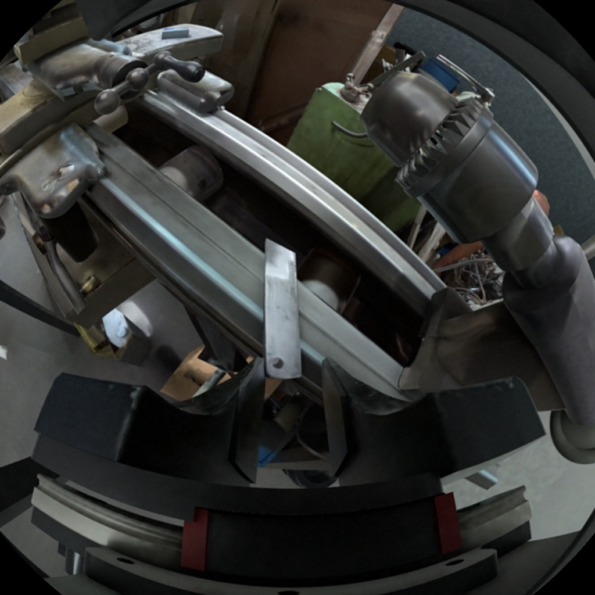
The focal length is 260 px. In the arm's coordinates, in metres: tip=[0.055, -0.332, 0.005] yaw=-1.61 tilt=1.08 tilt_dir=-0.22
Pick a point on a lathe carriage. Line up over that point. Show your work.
Lathe carriage: at (47, 157)
Going straight down, the gripper lands at: (287, 357)
Offset right in the image ≈ -0.205 m
Offset up in the image ≈ 0.128 m
Image right, in the arm's axes = (cos(yaw), sin(yaw)) = (cos(-1.61), sin(-1.61)) = (-0.039, -0.999)
Image up, in the arm's axes = (-sin(yaw), cos(yaw)) = (0.999, -0.039)
Move = offset right × image right + offset up × image up = -0.205 × (-0.039, -0.999) + 0.128 × (0.999, -0.039) = (0.136, 0.200) m
Target = tip + move = (0.055, -0.332) + (0.136, 0.200) = (0.191, -0.132) m
Length of the move = √(0.136² + 0.200²) = 0.242 m
Lined up already (within 0.02 m)? 0.242 ≥ 0.02, so no
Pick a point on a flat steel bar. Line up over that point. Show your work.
Flat steel bar: at (279, 286)
Going straight down, the gripper lands at: (287, 357)
Offset right in the image ≈ -0.004 m
Offset up in the image ≈ 0.044 m
Image right, in the arm's axes = (cos(yaw), sin(yaw)) = (cos(-1.61), sin(-1.61)) = (-0.039, -0.999)
Image up, in the arm's axes = (-sin(yaw), cos(yaw)) = (0.999, -0.039)
Move = offset right × image right + offset up × image up = -0.004 × (-0.039, -0.999) + 0.044 × (0.999, -0.039) = (0.044, 0.002) m
Target = tip + move = (0.055, -0.332) + (0.044, 0.002) = (0.099, -0.330) m
Length of the move = √(0.044² + 0.002²) = 0.044 m
Lined up already (within 0.02 m)? 0.044 ≥ 0.02, so no
